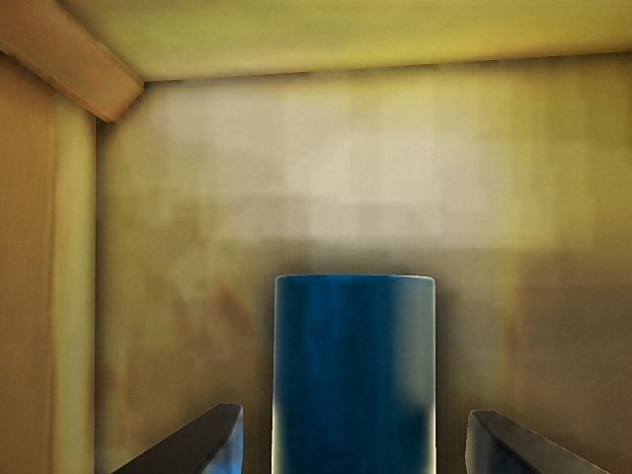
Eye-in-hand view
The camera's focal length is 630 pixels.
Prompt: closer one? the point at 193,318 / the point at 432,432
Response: The point at 432,432.

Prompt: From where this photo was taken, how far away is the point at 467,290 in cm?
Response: 12.9 cm.

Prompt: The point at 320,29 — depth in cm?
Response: 11.6 cm.

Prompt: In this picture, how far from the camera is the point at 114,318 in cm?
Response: 13.4 cm.

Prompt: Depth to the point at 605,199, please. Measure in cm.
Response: 12.9 cm.

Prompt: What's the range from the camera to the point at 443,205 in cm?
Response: 13.1 cm.

